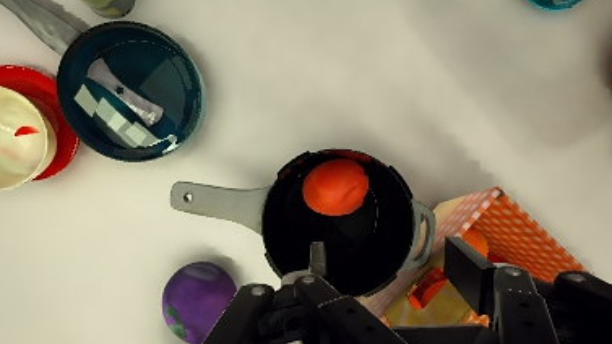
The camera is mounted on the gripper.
Let me know the depth of the red toy fruit @ (335, 190). Answer: 10.0 inches.
Find the true width of the red toy fruit @ (335, 190). Answer: 2.1 inches.
